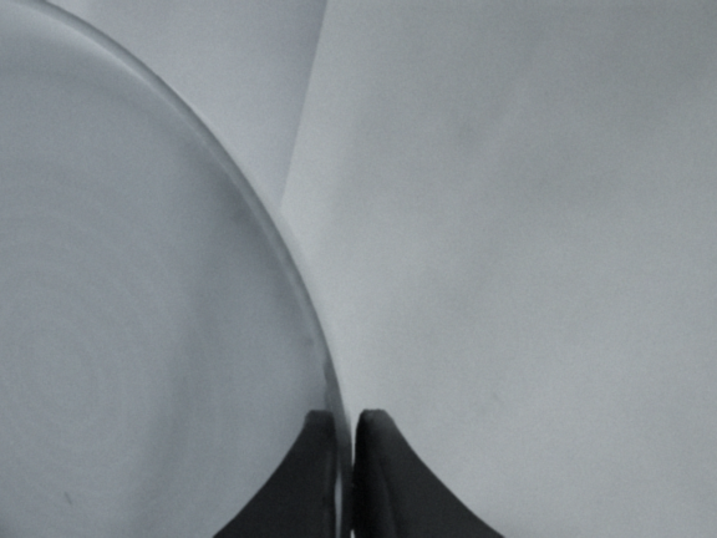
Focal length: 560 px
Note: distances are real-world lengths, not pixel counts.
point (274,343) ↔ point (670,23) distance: 133 millimetres.
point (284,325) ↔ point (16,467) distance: 111 millimetres.
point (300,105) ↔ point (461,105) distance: 146 millimetres.
